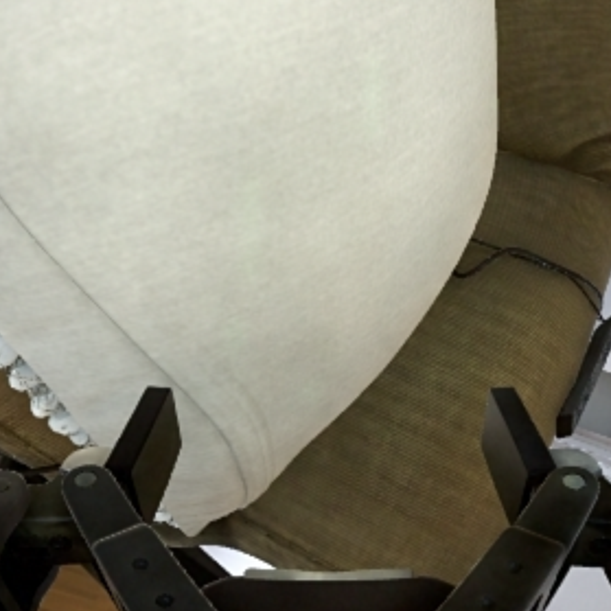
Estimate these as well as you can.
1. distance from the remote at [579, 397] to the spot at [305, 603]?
55.5 centimeters
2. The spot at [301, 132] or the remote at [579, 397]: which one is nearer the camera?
the spot at [301, 132]
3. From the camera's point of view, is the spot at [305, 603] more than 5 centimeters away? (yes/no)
yes
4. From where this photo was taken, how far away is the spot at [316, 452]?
48.1 centimeters
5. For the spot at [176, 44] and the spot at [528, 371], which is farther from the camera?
the spot at [528, 371]
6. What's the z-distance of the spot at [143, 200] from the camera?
17.2 centimeters
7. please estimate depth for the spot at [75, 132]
14.7 centimeters
